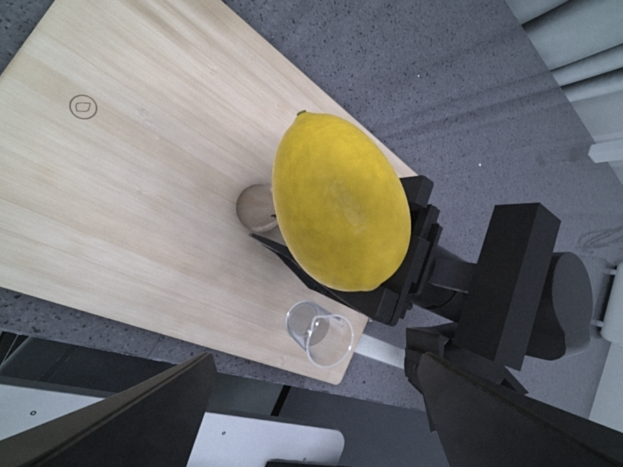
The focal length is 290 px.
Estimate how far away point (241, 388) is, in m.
1.207
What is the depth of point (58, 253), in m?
0.213
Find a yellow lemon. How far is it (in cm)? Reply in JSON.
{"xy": [331, 188], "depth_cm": 11.9}
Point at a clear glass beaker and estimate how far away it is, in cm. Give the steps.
Position in the image: (331, 335)
Endpoints: (293, 304), (345, 357)
Apparent size = sqrt((345 - 293)^2 + (357 - 304)^2) = 74 px
Actual size: about 7.1 cm
Distance from the camera = focal length * actual size / apparent size = 290 * 7.1 / 74 = 27.8 cm
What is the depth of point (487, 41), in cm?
44.2
